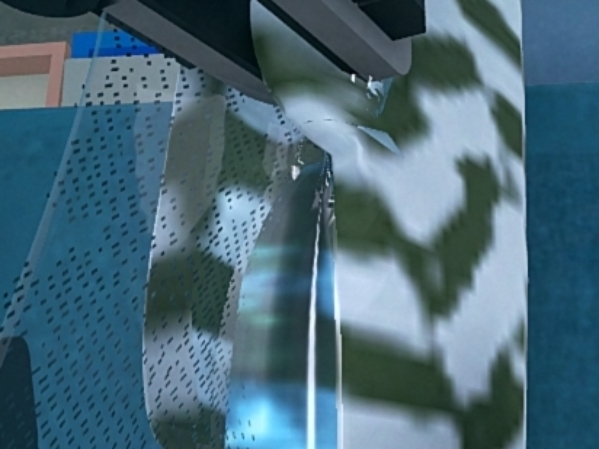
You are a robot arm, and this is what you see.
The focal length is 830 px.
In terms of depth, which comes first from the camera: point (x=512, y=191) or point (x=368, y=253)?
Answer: Point (x=368, y=253)
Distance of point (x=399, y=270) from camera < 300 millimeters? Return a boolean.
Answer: True
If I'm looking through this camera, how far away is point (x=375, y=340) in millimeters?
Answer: Roughly 116 millimeters
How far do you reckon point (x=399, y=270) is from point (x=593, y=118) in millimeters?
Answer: Roughly 295 millimeters
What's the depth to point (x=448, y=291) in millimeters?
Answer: Roughly 129 millimeters
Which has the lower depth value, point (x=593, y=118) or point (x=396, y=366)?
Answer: Point (x=396, y=366)
